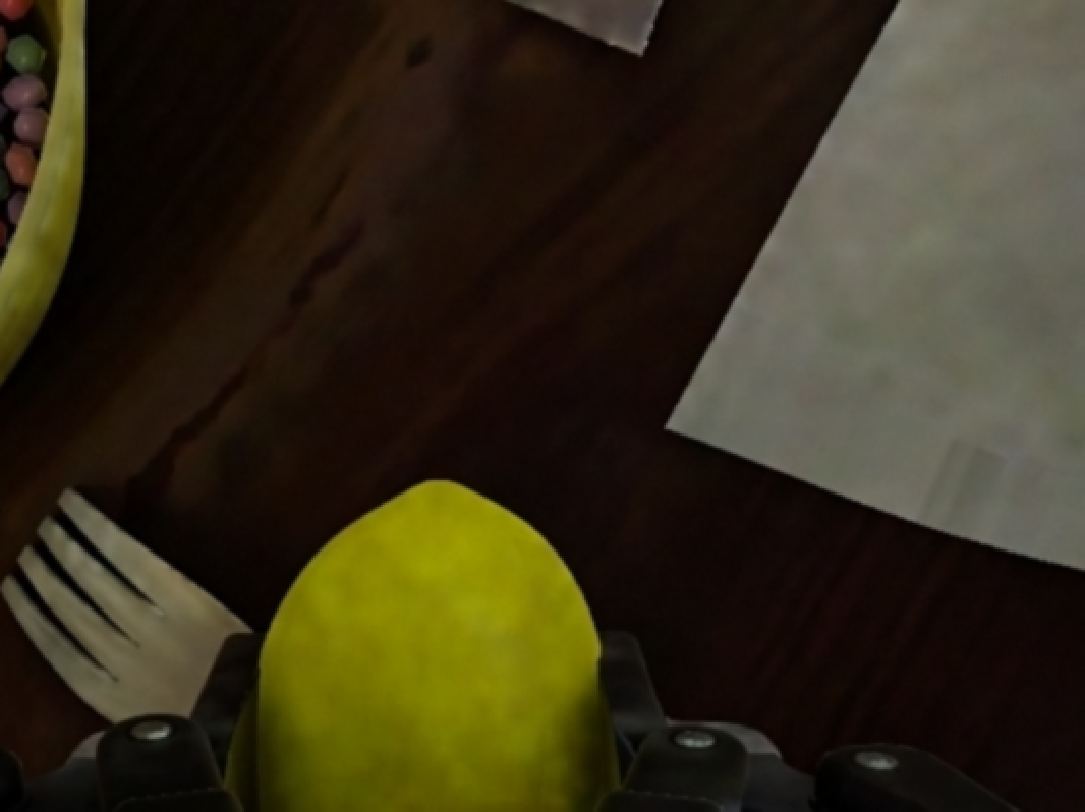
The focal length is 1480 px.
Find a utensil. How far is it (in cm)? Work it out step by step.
Pixel: (178, 648)
Edges: (66, 681), (160, 559)
Apparent size = √((160 − 66)² + (681 − 559)²) = 154 px
True size ≈ 2.4 cm
Distance from the camera = focal length × true size / apparent size = 1480 × 2.4 / 154 = 23.1 cm
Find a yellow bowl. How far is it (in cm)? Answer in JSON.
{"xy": [45, 241], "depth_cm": 20.3}
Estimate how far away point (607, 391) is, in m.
0.239
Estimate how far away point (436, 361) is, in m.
0.244
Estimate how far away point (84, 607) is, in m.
0.236
